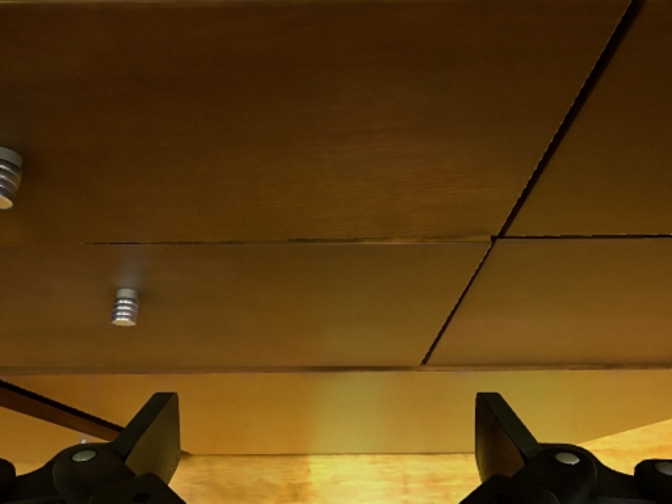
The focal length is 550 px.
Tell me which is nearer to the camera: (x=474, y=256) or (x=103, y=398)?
(x=474, y=256)

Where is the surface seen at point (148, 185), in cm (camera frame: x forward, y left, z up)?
(19.3, 6.5, 2.3)

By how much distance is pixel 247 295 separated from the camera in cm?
29.2

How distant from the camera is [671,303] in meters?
0.31

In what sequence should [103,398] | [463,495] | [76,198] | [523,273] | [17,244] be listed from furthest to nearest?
1. [463,495]
2. [103,398]
3. [523,273]
4. [17,244]
5. [76,198]

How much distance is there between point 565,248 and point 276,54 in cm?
16.7

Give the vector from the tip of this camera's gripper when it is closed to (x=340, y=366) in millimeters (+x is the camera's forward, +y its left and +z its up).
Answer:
(267, -6, -43)

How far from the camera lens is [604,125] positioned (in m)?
0.17

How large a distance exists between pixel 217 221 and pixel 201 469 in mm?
999

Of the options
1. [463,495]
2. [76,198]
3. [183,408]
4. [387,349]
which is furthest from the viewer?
[463,495]

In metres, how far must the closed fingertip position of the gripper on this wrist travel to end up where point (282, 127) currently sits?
0.09

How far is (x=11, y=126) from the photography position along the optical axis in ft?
0.53

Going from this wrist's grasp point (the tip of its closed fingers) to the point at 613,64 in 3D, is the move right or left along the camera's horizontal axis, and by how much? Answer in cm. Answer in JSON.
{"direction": "right", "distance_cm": 7.5}

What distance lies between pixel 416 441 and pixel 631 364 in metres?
0.52

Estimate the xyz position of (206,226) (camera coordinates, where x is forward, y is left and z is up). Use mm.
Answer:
(221, 51, 10)

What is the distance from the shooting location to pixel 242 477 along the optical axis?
42.60 inches

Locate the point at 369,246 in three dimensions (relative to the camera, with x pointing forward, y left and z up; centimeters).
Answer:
(23.7, -1.4, 0.3)

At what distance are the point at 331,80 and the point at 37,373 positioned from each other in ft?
1.31

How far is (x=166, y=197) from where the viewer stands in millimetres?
200

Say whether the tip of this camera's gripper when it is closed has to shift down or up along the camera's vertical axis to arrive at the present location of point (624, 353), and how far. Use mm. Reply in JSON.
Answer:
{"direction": "down", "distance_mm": 27}

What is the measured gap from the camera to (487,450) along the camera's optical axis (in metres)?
0.14

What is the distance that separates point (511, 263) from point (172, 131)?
168 millimetres

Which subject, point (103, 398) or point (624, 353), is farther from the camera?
point (103, 398)

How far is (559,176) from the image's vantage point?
19.3 centimetres

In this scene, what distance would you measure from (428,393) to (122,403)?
12.02 inches

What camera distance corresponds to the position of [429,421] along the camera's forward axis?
0.70 meters

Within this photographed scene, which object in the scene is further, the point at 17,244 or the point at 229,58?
the point at 17,244
